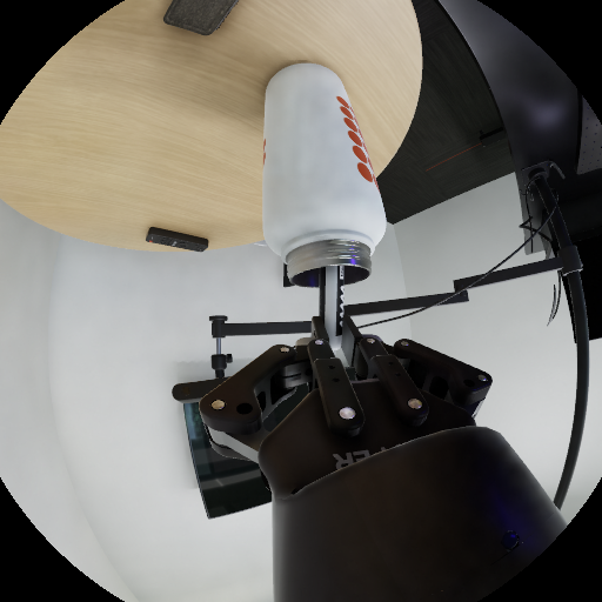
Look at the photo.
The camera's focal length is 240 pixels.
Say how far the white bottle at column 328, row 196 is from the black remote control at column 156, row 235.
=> The vector from the white bottle at column 328, row 196 to the black remote control at column 156, row 235 has a length of 487 mm.
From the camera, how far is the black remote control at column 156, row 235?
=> The black remote control at column 156, row 235 sits 463 mm from the camera.
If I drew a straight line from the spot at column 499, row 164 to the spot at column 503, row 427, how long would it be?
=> A straight line from the spot at column 499, row 164 to the spot at column 503, row 427 would be 1754 mm long.
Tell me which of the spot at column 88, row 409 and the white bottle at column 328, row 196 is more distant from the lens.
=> Of the spot at column 88, row 409 and the white bottle at column 328, row 196, the one farther from the camera is the spot at column 88, row 409.
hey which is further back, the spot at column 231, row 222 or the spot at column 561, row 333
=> Of the spot at column 231, row 222 and the spot at column 561, row 333, the more distant from the viewpoint is the spot at column 561, row 333.
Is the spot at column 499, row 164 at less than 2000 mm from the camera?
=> Yes.
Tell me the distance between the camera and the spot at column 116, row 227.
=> In this image, the depth of the spot at column 116, row 227 is roughly 426 mm.
